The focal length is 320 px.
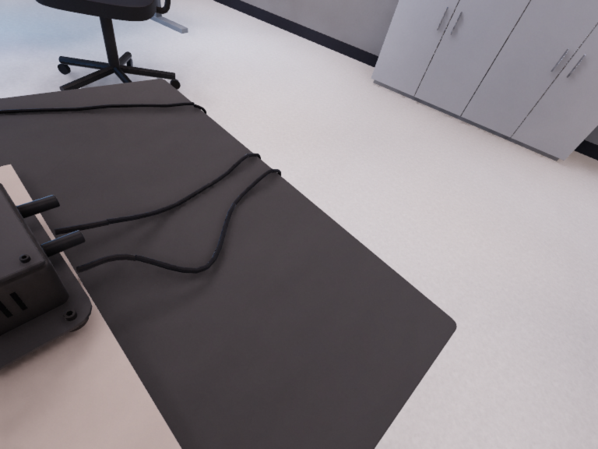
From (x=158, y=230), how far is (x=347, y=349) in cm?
19.7

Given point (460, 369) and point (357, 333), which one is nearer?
point (357, 333)

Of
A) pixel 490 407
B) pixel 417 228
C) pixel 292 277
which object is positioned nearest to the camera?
pixel 292 277

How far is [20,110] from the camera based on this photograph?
367 mm

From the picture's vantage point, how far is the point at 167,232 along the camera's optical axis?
294 mm

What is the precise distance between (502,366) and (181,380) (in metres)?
1.230

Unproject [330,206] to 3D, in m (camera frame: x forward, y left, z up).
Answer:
(1.487, -0.147, 0.082)

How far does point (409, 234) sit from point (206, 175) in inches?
50.12

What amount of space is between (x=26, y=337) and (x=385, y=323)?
0.252 metres

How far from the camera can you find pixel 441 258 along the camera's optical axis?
55.19 inches

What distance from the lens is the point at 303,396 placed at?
0.221 m

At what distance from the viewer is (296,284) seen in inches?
11.20

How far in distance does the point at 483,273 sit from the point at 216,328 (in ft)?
4.746

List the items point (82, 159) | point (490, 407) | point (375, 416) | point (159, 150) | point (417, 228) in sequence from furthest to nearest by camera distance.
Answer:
point (417, 228), point (490, 407), point (159, 150), point (82, 159), point (375, 416)

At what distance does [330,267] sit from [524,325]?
1303 millimetres

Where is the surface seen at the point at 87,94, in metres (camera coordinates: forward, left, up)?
(0.426, 0.283, 0.173)

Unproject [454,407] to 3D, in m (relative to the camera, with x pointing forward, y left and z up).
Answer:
(0.957, -0.467, -0.549)

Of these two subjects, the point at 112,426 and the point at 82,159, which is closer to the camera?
the point at 112,426

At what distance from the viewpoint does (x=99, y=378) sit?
7.65 inches

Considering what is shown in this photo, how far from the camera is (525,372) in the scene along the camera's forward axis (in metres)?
1.090

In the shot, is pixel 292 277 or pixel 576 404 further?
pixel 576 404

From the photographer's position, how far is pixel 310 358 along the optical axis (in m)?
0.240

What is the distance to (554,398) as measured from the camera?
1.046 metres
